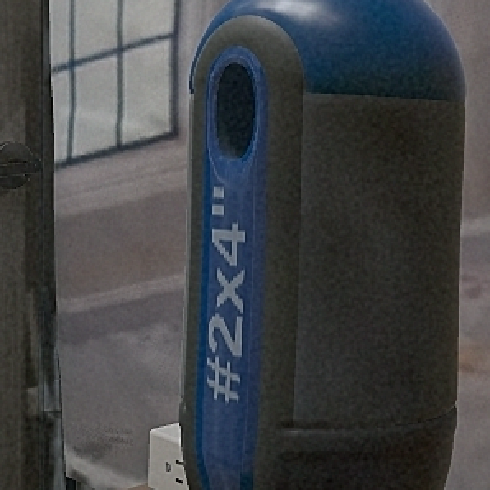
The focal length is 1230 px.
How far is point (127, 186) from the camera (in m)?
0.97
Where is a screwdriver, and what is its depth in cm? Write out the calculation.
Position in the image: (323, 466)
Edges: (184, 274), (458, 282)
Span in pixels = √((458 − 184)² + (282 − 274)²) = 274 px
True span ≈ 3.2 cm
Depth = focal length × true span ÷ span in pixels = 1230 × 3.2 ÷ 274 = 14.4 cm
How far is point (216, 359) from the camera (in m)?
0.14
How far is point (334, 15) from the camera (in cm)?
13.5
